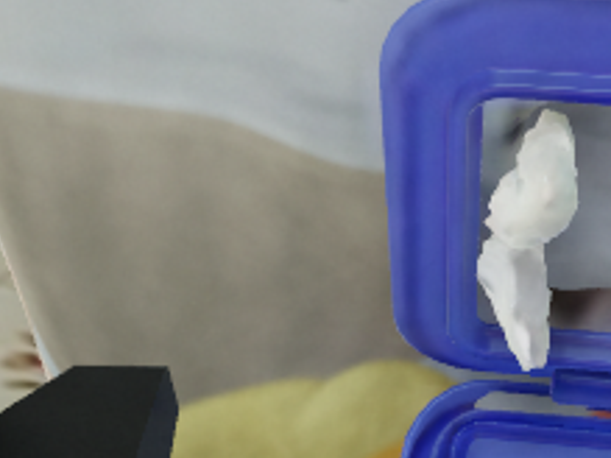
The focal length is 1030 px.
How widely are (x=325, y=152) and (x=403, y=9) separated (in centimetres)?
2.3

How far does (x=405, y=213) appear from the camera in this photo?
0.386 feet

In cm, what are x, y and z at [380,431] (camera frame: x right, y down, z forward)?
(1.1, 2.8, 14.4)

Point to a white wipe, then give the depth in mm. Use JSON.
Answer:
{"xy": [520, 244], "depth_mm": 106}

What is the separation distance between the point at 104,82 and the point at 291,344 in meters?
0.04

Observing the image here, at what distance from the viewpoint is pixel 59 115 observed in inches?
5.04

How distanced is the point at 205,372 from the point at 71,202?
28mm

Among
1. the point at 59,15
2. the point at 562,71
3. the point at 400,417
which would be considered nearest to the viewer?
the point at 562,71

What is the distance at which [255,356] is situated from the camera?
13.7 centimetres

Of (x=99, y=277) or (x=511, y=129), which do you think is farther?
(x=99, y=277)

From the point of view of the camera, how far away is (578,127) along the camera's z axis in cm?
10.8

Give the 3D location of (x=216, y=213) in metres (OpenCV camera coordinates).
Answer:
(-0.011, -0.002, 0.128)

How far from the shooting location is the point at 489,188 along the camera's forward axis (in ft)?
0.37

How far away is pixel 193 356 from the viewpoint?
13.7cm

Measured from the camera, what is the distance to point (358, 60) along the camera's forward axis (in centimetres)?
10.4

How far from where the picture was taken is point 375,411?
0.472 feet

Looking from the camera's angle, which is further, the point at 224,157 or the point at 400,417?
the point at 400,417

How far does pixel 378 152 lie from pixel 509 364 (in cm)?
4.0
